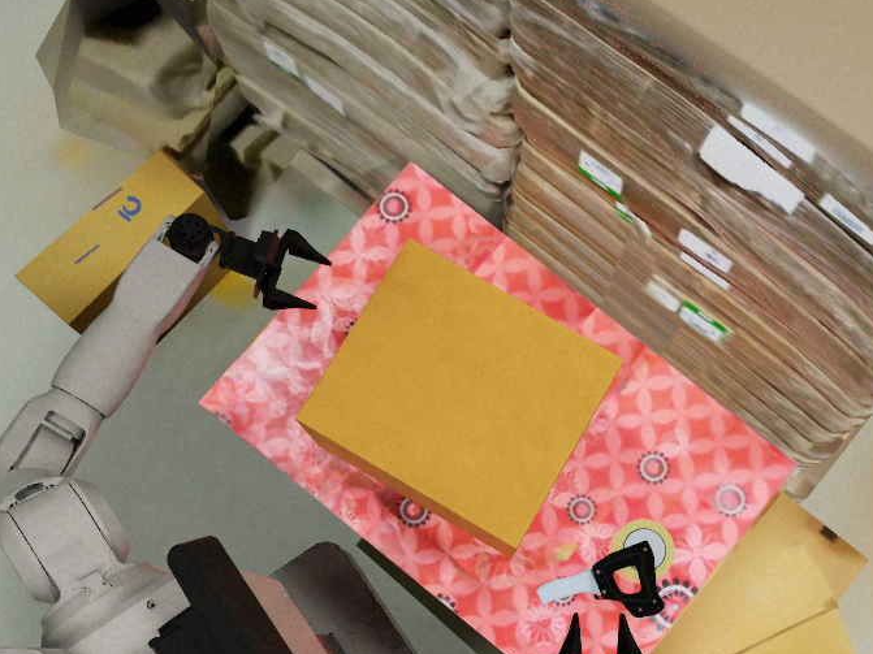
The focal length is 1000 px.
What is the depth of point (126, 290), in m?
1.520
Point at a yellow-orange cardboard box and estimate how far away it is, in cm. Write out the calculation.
Pixel: (429, 398)
Endpoints: (348, 334), (568, 459)
Span in pixels = sqrt((568 - 348)^2 + (459 - 334)^2) = 253 px
Physical span ≈ 41.2 cm
Depth = focal length * physical span / span in pixels = 1000 * 41.2 / 253 = 162.8 cm
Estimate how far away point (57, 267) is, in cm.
226.9
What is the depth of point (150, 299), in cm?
152.6
